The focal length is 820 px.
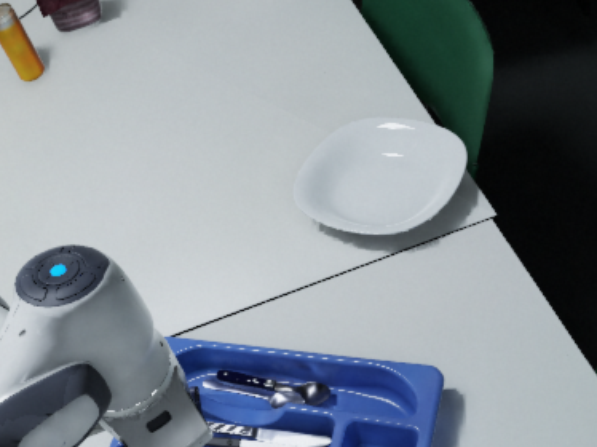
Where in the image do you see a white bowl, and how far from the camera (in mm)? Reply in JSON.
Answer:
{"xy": [415, 155], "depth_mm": 1155}

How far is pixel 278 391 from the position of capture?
37.11 inches

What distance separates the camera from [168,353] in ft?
2.208

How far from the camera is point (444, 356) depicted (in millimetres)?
939

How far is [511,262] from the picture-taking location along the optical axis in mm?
1010

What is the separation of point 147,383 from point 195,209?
57.0 cm

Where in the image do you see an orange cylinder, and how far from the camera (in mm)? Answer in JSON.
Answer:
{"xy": [24, 67], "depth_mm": 1518}

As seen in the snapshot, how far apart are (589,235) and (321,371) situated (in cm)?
119.9

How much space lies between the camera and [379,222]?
1093 mm

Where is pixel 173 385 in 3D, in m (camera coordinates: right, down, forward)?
(-0.104, 0.135, 0.669)

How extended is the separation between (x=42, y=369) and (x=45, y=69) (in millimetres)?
1108

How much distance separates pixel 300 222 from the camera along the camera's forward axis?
1.133 m

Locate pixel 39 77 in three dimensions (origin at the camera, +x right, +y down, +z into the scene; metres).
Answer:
(-0.493, -0.277, 1.546)

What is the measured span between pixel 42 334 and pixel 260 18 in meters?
1.035

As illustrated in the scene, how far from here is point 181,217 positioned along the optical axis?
1192mm

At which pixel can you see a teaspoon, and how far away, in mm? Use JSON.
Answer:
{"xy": [312, 398], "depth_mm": 931}

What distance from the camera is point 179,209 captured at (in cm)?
120.5
